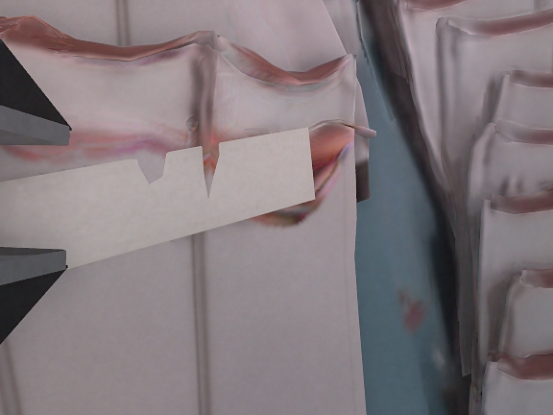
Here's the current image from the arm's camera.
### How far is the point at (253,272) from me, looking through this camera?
Estimated at 23.7 centimeters.

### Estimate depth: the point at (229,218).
21.9 centimeters.

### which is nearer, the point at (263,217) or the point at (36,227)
The point at (36,227) is in front.

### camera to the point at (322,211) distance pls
Around 26.6 centimeters.

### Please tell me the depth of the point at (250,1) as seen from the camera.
Estimated at 26.0 centimeters.

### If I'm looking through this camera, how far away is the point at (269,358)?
The depth is 24.6 centimeters.

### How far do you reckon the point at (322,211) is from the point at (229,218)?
Approximately 6.5 centimeters.

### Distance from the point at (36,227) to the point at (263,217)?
It's about 10.3 centimeters.

